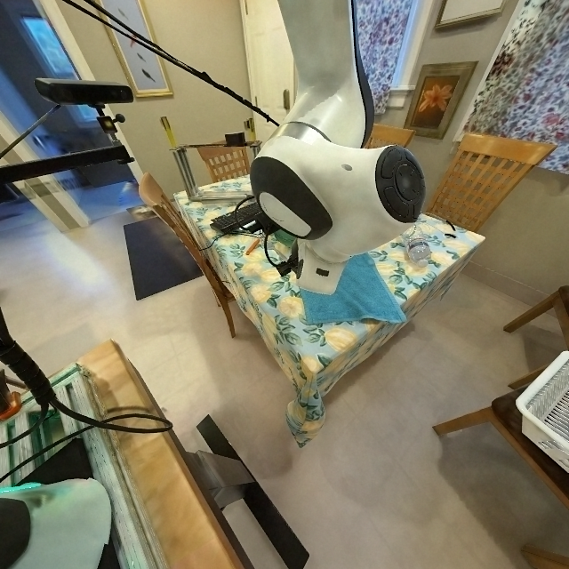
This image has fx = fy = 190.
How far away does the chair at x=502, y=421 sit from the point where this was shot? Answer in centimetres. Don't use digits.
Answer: Sixty-three centimetres
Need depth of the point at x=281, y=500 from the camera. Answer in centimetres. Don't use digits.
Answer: Eighty-one centimetres
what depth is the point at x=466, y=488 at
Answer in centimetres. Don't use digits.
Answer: Eighty-two centimetres
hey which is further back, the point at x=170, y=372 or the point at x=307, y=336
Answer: The point at x=170, y=372
